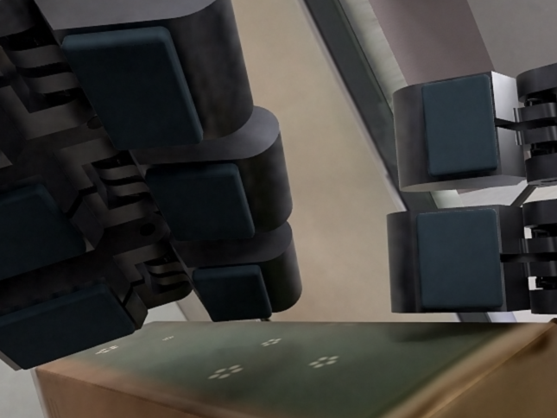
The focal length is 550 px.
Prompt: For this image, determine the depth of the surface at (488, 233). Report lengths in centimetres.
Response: Around 12.2 centimetres

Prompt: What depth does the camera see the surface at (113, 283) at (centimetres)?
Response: Around 13.2 centimetres

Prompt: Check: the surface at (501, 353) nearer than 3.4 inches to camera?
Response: No

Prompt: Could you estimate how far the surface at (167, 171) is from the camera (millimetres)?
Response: Around 104 millimetres

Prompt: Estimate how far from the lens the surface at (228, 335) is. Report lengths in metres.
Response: Around 0.197 metres

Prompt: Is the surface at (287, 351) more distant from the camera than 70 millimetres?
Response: Yes

